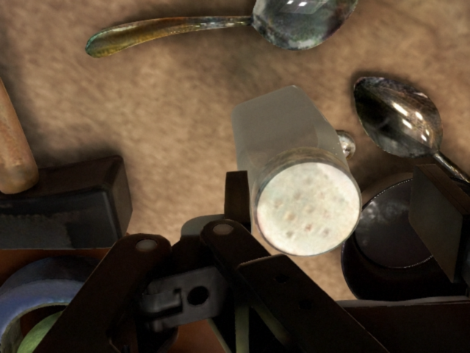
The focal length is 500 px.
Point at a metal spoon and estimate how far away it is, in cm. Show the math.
Pixel: (399, 118)
Edge pixels: (403, 157), (426, 94)
Size in the image = sqrt((426 - 403)^2 + (157 - 94)^2) = 67 px
Physical size: about 3.6 cm
Depth = focal length * physical size / size in the image = 500 * 3.6 / 67 = 26.9 cm
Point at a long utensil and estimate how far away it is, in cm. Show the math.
Pixel: (310, 28)
Edge pixels: (98, 32), (344, 22)
Size in the image = sqrt((344 - 98)^2 + (32 - 22)^2) = 246 px
Physical size: about 12.6 cm
Depth = focal length * physical size / size in the image = 500 * 12.6 / 246 = 25.6 cm
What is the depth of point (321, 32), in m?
0.26
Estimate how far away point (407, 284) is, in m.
0.31
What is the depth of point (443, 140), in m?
0.29
